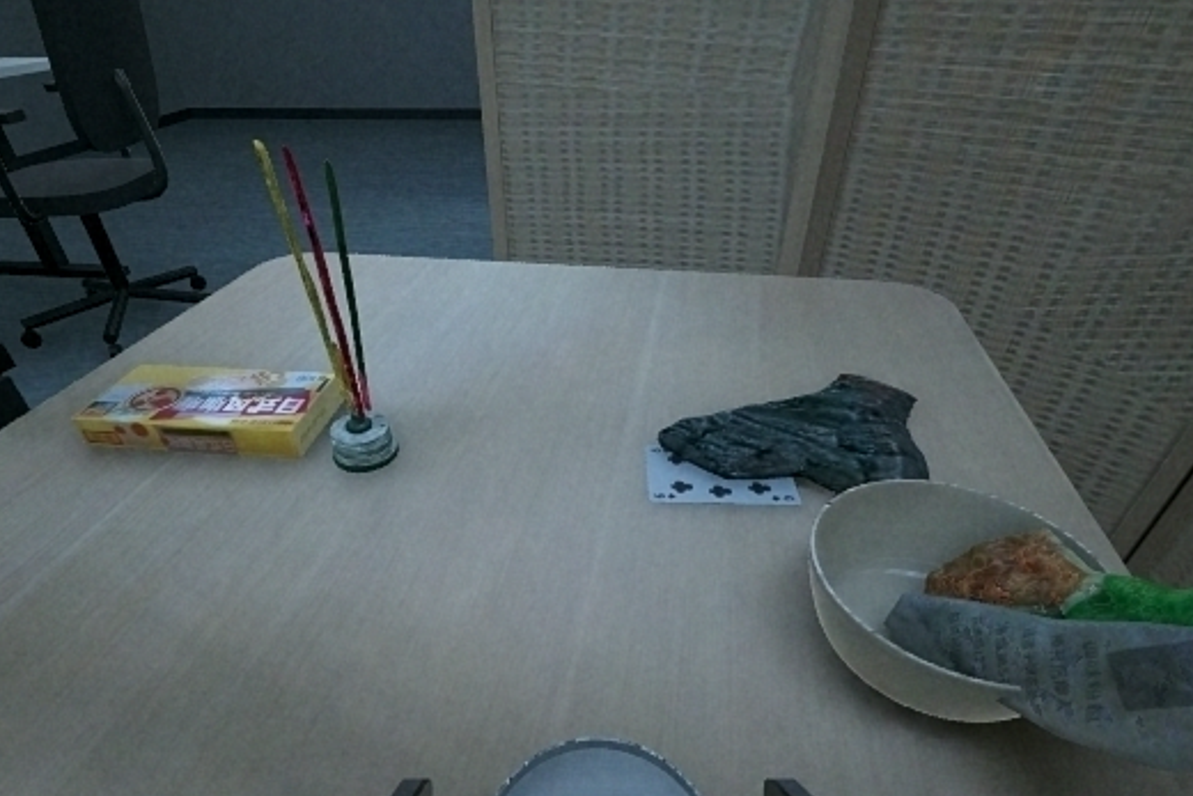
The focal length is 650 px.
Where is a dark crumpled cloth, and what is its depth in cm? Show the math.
Pixel: (785, 432)
Edges: (677, 455), (905, 425)
Span in pixels = √((905 - 677)² + (455 - 425)²) = 230 px
Actual span ≈ 15.2 cm
Distance from the camera = focal length × actual span / span in pixels = 650 × 15.2 / 230 = 43.0 cm
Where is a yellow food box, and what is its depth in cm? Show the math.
Pixel: (168, 407)
Edges: (87, 405), (332, 416)
Span in pixels = √((332 - 87)² + (416 - 405)²) = 245 px
Actual span ≈ 16.0 cm
Distance from the camera = focal length × actual span / span in pixels = 650 × 16.0 / 245 = 42.4 cm
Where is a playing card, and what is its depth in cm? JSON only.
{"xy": [703, 485], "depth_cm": 38.6}
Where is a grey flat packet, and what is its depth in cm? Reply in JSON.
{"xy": [1072, 696], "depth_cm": 20.3}
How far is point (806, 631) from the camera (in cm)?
30.3
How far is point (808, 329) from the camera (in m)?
0.551
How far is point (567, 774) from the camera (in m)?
0.159
